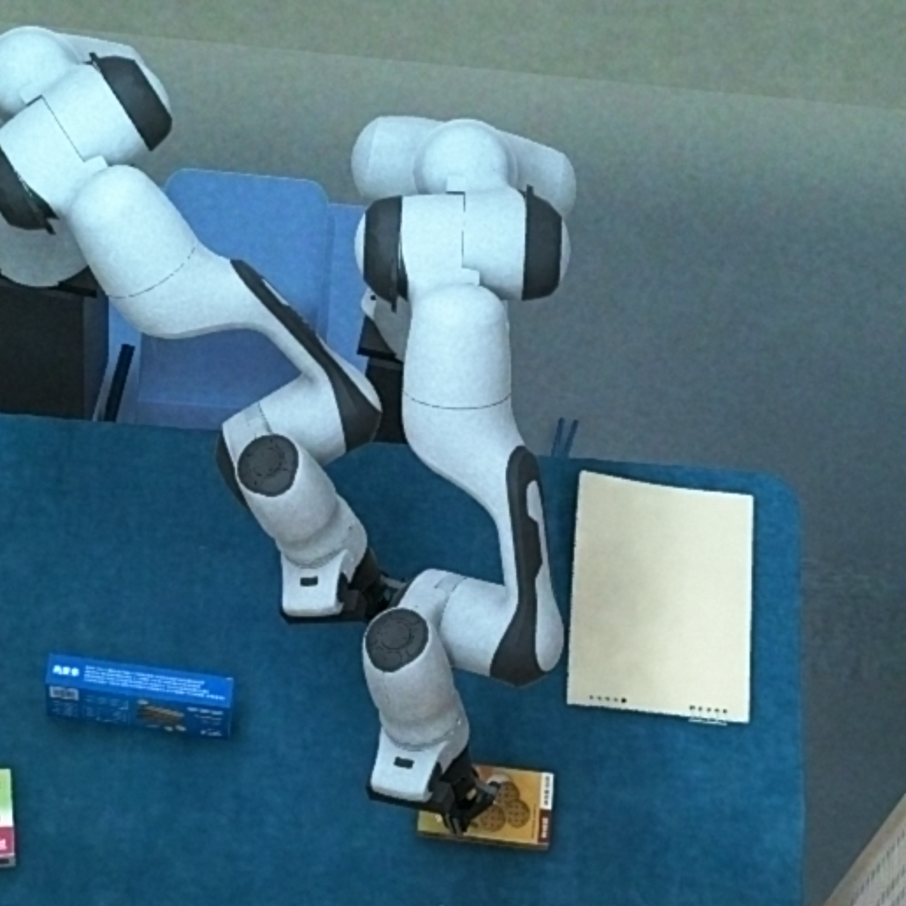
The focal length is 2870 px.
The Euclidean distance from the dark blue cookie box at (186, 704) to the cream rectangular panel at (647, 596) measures 0.59 metres.
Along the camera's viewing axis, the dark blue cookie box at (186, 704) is 3.24 metres out.
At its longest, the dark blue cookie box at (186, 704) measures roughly 0.21 metres.
